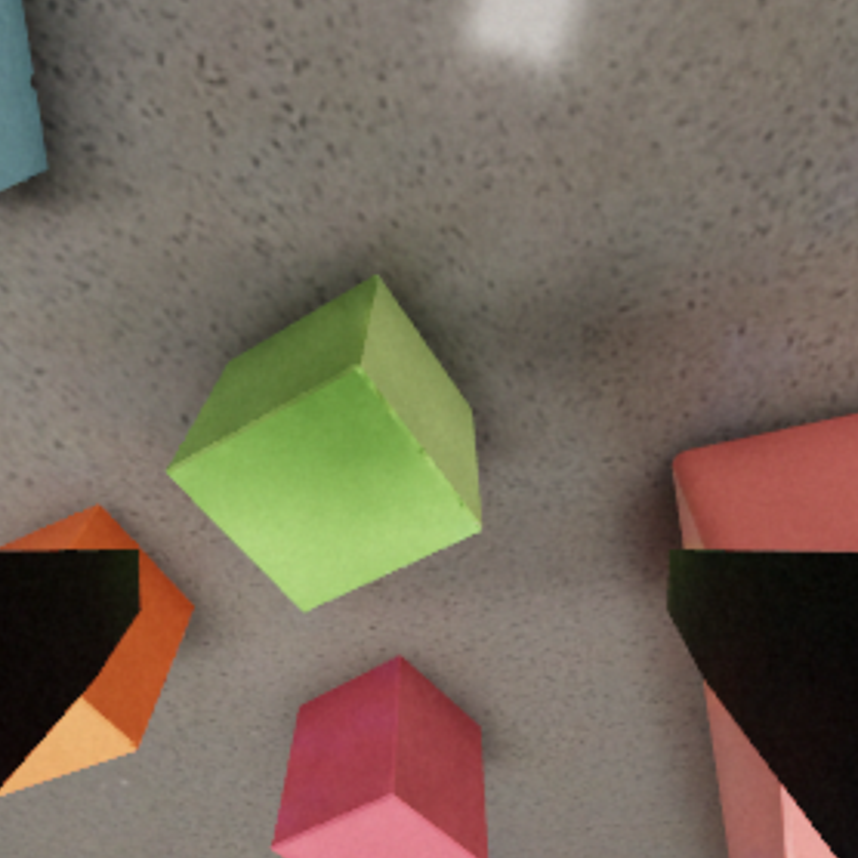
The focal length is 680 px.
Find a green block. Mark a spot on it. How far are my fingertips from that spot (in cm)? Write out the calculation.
Where the fingertips would meet: at (404, 569), depth ≈ 10.7 cm
Green block: at (294, 486), depth ≈ 16.2 cm
Forward = object depth - fingertip depth = 16.2 - 10.7 = 5.5 cm
Right of the fingertips ≈ -2.8 cm
Down from the fingertips ≈ -0.3 cm
Total distance = √(forward² + right² + down²) = √(5.5² + (-2.8)² + (-0.3)²) = 6.2 cm
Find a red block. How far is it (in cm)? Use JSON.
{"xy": [350, 794], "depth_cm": 23.4}
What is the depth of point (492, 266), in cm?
19.5
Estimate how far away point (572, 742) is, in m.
0.298
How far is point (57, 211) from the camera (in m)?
0.189
